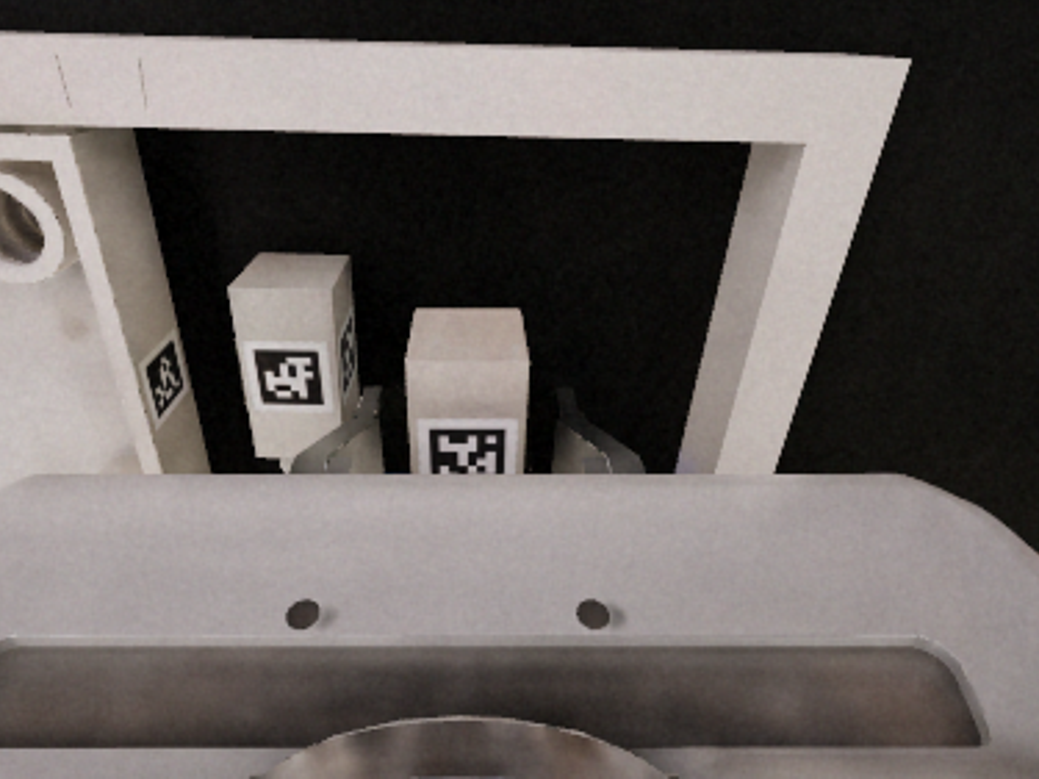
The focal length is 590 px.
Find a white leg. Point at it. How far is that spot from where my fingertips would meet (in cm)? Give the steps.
Where the fingertips would meet: pixel (468, 407), depth ≈ 17.4 cm
White leg: pixel (472, 389), depth ≈ 14.6 cm
Forward = object depth − fingertip depth = 14.6 − 17.4 = -2.8 cm
Right of the fingertips ≈ 0.1 cm
Down from the fingertips ≈ -0.8 cm
Distance = √(forward² + right² + down²) = √((-2.8)² + 0.1² + (-0.8)²) = 2.9 cm
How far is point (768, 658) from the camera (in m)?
0.090
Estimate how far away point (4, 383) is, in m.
0.211
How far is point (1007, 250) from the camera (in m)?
0.197
